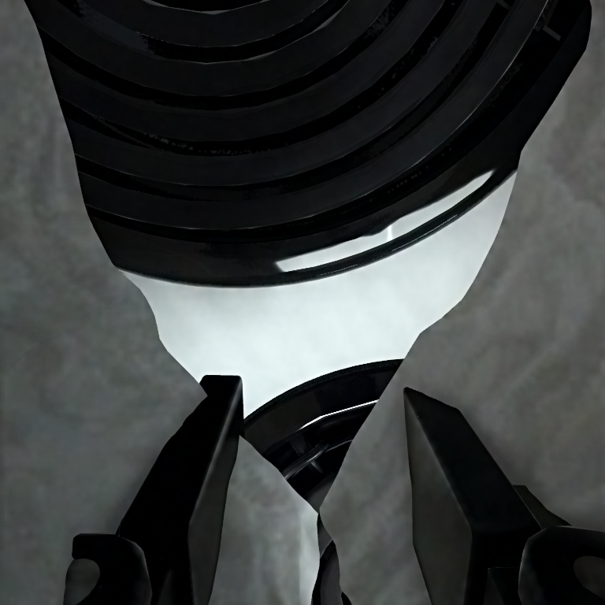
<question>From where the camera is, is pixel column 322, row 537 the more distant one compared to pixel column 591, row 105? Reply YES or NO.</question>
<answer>YES.</answer>
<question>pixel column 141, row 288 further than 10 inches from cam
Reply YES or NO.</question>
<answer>NO.</answer>
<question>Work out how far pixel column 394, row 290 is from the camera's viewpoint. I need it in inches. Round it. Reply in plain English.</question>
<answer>The camera is separated from pixel column 394, row 290 by 5 inches.</answer>
